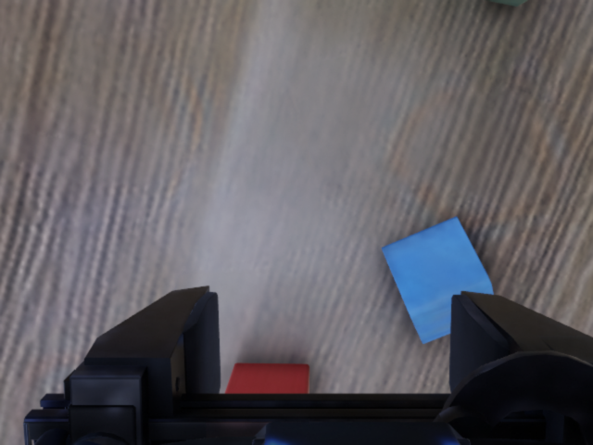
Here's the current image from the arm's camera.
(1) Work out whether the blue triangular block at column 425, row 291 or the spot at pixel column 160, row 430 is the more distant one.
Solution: the blue triangular block at column 425, row 291
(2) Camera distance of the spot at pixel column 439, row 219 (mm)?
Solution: 231 mm
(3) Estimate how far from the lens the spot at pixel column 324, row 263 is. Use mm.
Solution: 236 mm
